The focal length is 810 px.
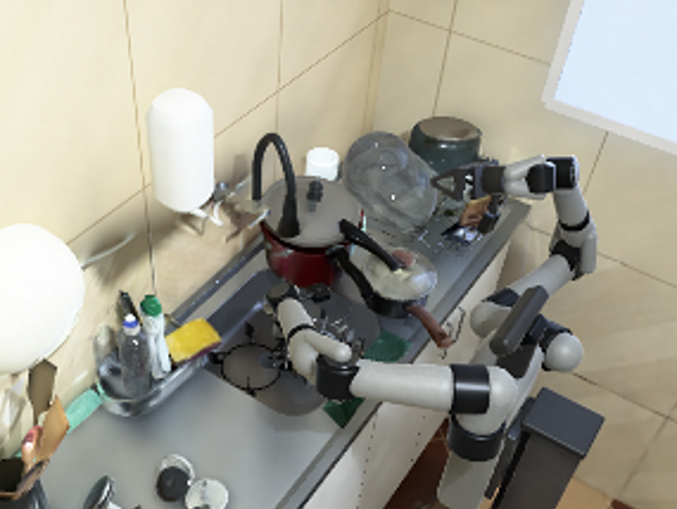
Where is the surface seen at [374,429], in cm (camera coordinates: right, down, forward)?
(8.6, 43.4, 197.5)

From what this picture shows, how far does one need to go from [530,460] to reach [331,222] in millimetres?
735

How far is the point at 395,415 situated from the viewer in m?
2.120

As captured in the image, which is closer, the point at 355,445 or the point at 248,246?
the point at 355,445

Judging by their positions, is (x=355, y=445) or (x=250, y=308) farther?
(x=250, y=308)

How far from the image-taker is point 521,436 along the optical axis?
1.567 m

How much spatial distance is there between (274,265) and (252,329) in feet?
0.555

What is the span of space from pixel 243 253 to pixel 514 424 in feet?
2.802

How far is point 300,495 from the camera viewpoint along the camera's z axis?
1.599 meters

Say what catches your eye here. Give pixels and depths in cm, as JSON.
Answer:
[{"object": "tap", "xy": [288, 215], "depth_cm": 171.3}, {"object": "large transparent bowl", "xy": [412, 212], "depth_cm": 206.6}, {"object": "clear bottle", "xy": [141, 374], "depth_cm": 164.2}, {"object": "sponge", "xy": [195, 343], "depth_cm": 176.6}]

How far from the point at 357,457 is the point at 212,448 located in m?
0.430

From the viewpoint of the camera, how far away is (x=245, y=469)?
5.374ft

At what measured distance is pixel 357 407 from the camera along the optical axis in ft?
5.834

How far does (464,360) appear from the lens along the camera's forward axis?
8.820ft

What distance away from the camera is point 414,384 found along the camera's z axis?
1373 mm

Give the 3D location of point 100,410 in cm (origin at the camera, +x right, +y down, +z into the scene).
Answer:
(-51.8, 34.2, 171.2)

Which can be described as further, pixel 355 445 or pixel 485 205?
pixel 485 205

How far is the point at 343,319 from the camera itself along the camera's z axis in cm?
199.8
